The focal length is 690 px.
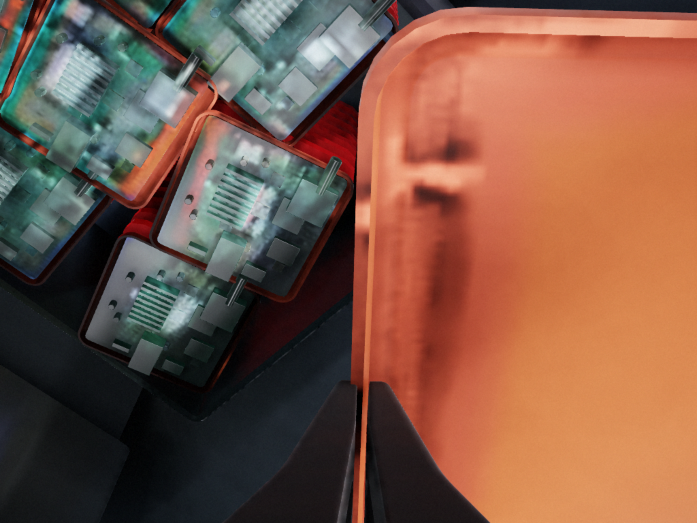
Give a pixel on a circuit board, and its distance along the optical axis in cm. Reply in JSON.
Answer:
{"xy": [114, 119], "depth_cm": 51.3}

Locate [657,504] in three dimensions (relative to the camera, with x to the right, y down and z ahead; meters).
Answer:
(0.061, 0.048, 0.136)

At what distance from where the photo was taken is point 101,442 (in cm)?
95.9

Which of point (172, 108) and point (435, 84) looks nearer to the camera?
point (435, 84)

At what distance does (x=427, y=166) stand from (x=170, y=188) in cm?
45.5

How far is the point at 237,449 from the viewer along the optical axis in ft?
4.216

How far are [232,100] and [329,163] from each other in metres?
0.087

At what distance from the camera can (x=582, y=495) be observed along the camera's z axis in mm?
136

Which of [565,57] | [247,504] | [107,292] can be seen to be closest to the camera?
[247,504]

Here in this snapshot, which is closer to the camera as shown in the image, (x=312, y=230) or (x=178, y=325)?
(x=312, y=230)

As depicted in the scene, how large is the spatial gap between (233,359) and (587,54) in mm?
647

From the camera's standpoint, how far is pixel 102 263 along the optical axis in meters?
0.714

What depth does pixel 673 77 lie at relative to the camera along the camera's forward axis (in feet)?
0.309

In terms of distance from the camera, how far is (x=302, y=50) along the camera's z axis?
0.487 meters

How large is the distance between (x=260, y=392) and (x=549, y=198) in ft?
3.768

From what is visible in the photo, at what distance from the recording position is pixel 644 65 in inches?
3.68

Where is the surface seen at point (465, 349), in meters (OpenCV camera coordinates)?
(0.020, 0.015, 0.119)

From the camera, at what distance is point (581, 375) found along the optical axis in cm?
12.1
